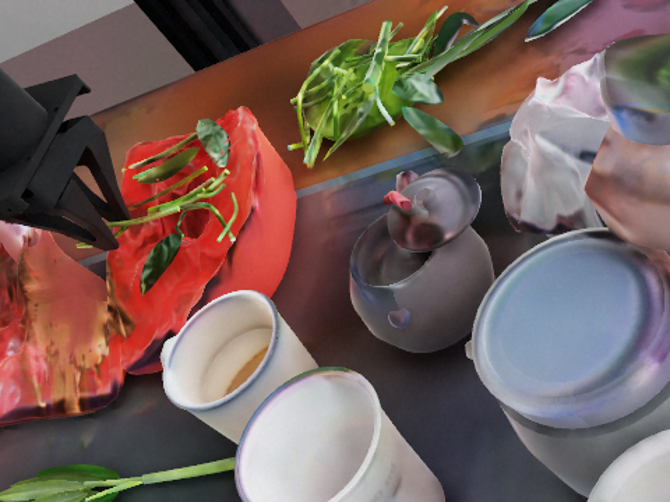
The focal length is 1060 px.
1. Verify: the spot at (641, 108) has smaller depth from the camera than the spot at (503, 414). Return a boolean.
True
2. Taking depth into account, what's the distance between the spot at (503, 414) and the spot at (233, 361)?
169 mm
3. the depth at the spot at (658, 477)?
424 mm
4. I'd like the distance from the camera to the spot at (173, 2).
1208 mm
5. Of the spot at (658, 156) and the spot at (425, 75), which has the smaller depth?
The spot at (658, 156)
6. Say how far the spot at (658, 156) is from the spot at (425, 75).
306 mm
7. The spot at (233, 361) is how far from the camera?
630 mm
